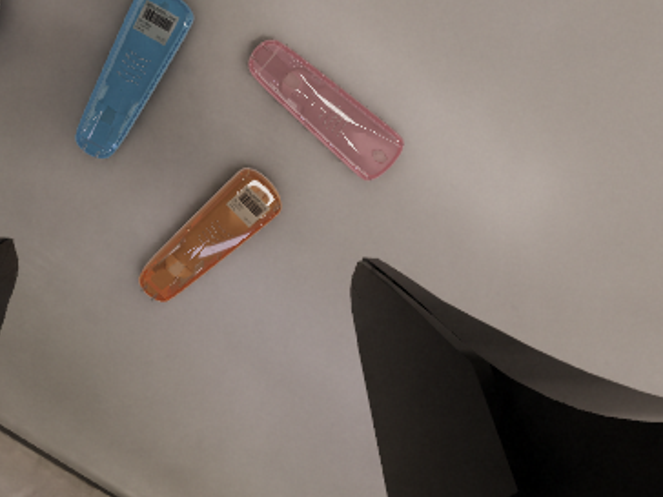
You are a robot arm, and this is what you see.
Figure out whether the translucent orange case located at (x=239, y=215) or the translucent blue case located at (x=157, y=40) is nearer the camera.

the translucent blue case

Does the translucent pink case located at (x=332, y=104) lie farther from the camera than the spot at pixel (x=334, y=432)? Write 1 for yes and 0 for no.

0

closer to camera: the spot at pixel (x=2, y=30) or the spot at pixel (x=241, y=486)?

the spot at pixel (x=2, y=30)

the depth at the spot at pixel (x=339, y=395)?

34.1 cm

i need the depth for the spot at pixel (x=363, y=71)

26.7 cm

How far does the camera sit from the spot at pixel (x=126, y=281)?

29.4 cm

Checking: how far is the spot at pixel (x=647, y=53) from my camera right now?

28.5 cm

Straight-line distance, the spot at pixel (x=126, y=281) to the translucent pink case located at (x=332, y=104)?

14.5 cm

